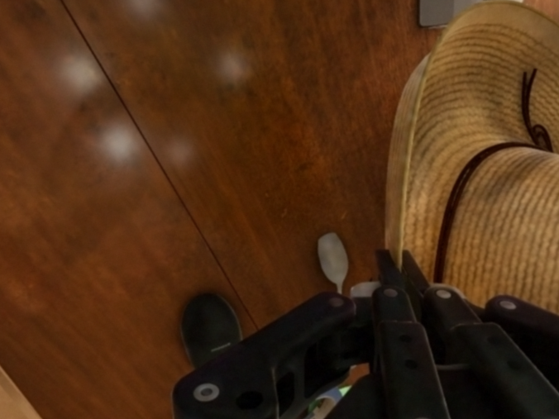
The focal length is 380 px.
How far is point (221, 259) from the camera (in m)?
0.412
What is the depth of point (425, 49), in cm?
47.1
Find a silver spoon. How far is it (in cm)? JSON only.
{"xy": [336, 254], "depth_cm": 47.3}
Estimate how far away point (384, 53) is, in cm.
44.1
